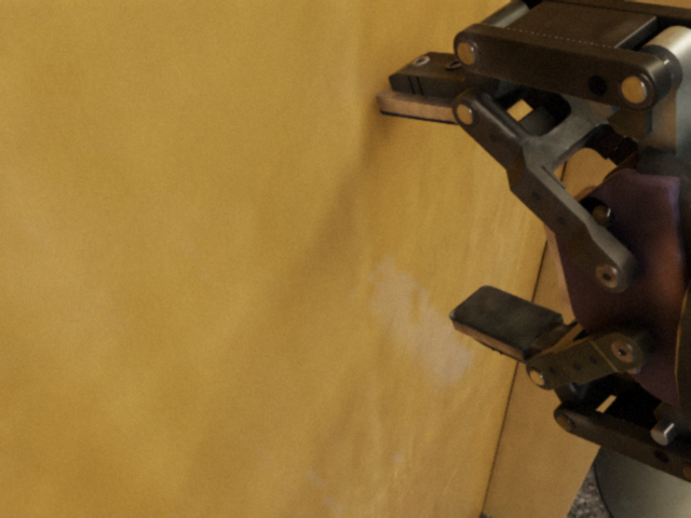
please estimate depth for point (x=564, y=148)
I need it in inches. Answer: about 8.2 inches
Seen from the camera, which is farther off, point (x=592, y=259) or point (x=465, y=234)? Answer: point (x=465, y=234)
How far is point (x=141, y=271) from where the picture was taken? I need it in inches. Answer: about 7.0 inches
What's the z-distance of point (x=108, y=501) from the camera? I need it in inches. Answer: about 8.0 inches
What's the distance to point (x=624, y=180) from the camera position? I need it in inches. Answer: about 7.3 inches
